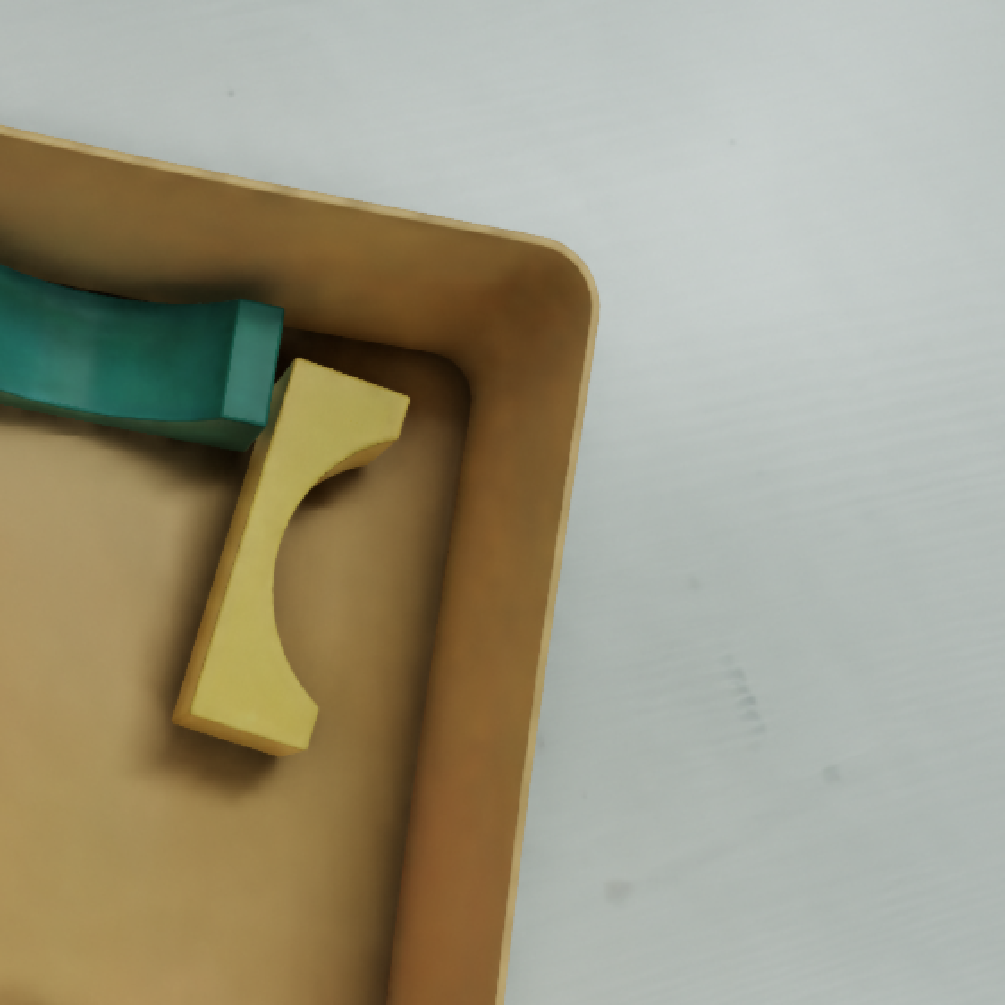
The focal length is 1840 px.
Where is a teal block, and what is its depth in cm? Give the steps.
Location: (122, 356)
Endpoints: (69, 418), (94, 293)
Apparent size = sqrt((94 - 69)^2 + (418 - 293)^2) = 127 px
Physical size: about 2.6 cm
Depth = focal length * physical size / apparent size = 1840 * 2.6 / 127 = 37.7 cm
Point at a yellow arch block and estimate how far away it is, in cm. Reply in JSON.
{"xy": [236, 621], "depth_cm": 36.3}
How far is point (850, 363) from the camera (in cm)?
42.1
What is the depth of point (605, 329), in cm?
41.0
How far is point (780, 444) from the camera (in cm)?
41.7
